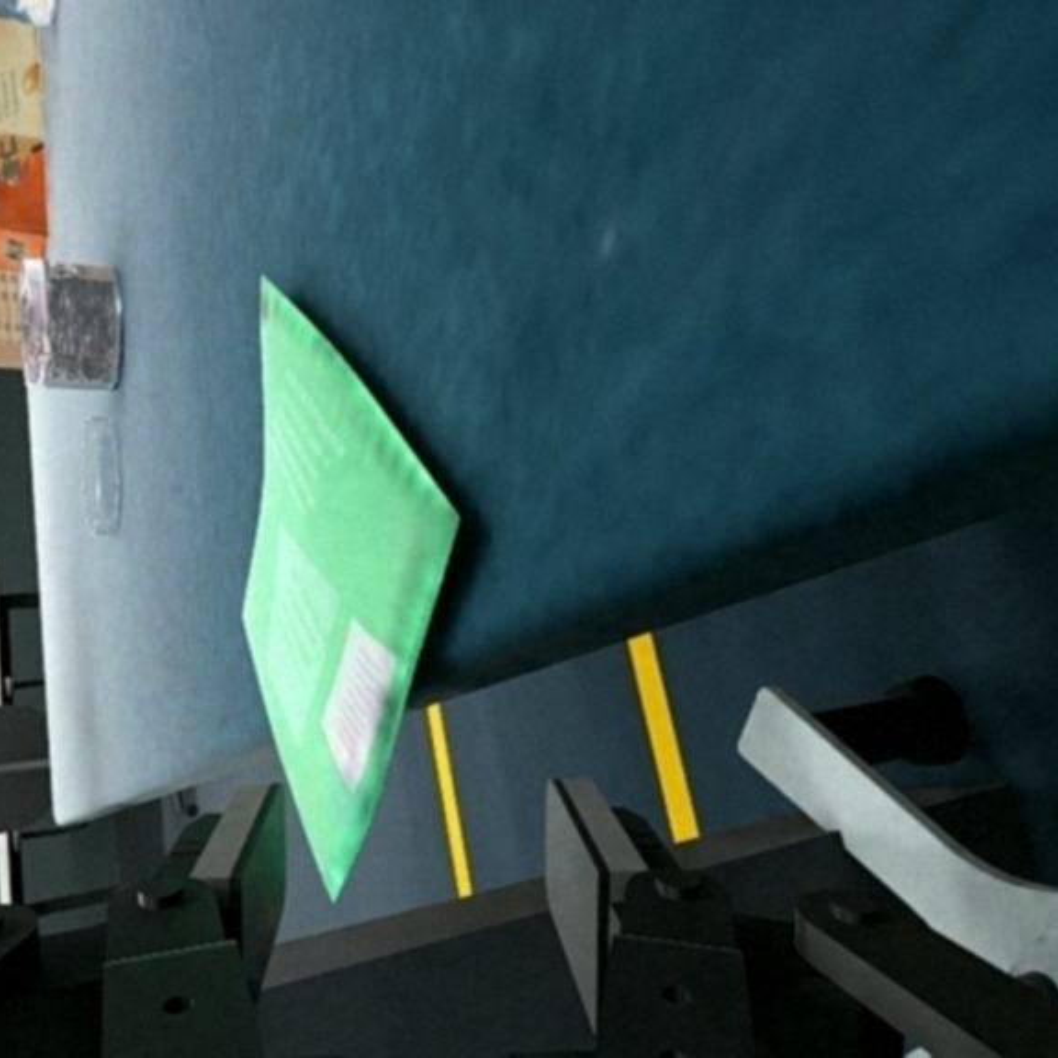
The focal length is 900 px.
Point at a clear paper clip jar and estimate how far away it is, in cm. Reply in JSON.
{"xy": [87, 294], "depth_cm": 40.3}
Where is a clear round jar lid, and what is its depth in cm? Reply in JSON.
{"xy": [101, 469], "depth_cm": 43.7}
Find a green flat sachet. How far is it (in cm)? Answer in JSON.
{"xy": [360, 585], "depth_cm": 15.6}
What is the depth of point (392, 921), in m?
0.638
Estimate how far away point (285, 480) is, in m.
0.194
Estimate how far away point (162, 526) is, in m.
0.350
